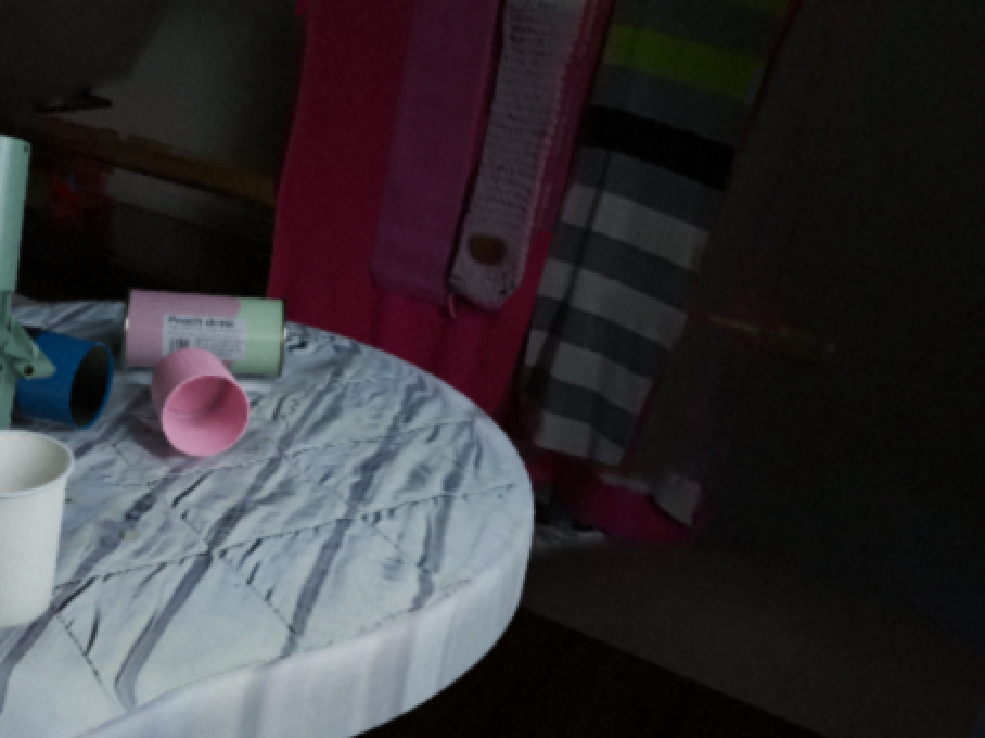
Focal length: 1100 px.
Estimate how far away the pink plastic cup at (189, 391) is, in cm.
80.0
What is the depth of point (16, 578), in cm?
56.0
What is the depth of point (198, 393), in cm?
82.6
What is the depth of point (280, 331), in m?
0.88
